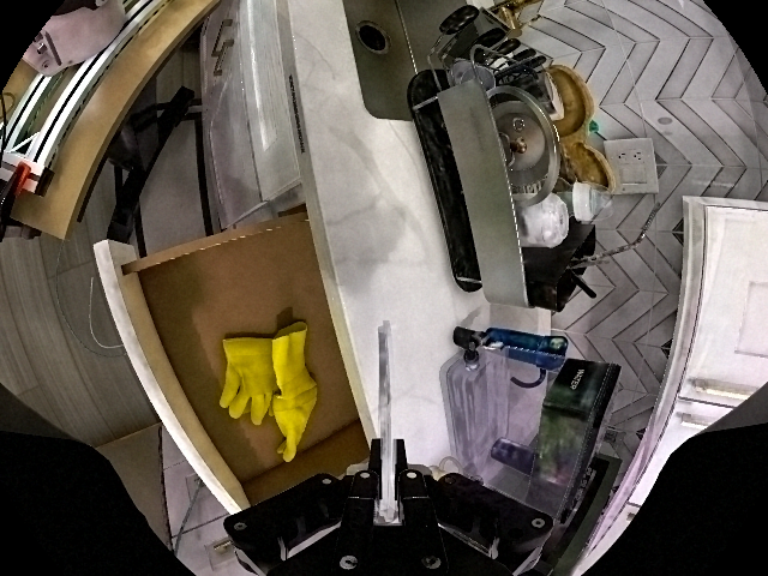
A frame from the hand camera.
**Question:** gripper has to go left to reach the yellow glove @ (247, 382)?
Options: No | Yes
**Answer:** Yes

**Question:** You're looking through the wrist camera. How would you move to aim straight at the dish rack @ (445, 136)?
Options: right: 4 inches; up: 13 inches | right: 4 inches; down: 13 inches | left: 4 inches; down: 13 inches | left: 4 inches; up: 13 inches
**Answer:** right: 4 inches; up: 13 inches

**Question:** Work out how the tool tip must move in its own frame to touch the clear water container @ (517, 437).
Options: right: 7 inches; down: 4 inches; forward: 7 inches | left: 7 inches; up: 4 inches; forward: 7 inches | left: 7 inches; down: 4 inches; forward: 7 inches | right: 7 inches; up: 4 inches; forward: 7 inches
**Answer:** right: 7 inches; down: 4 inches; forward: 7 inches

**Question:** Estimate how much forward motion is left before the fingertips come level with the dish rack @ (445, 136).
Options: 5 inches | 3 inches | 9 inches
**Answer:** 9 inches

